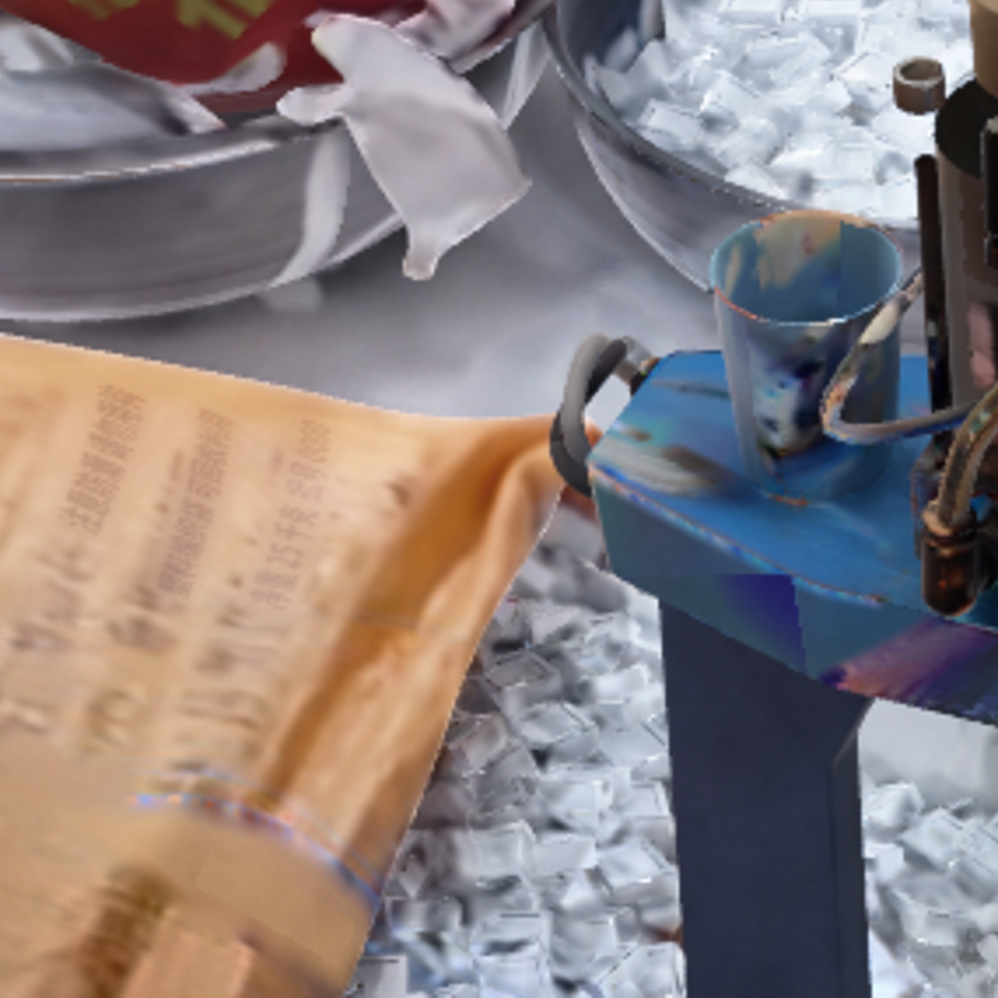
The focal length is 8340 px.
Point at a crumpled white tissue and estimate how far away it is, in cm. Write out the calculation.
Location: (411, 159)
Edge pixels: (318, 25), (476, 227)
Apparent span = sqrt((476 - 318)^2 + (227 - 25)^2) = 256 px
True span ≈ 8.2 cm
Distance = focal length * true span / apparent span = 8340 * 8.2 / 256 = 267.1 cm
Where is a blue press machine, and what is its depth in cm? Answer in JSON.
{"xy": [761, 898], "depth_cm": 223.0}
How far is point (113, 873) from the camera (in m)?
2.34
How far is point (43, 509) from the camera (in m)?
2.46
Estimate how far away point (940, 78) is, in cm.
201.0
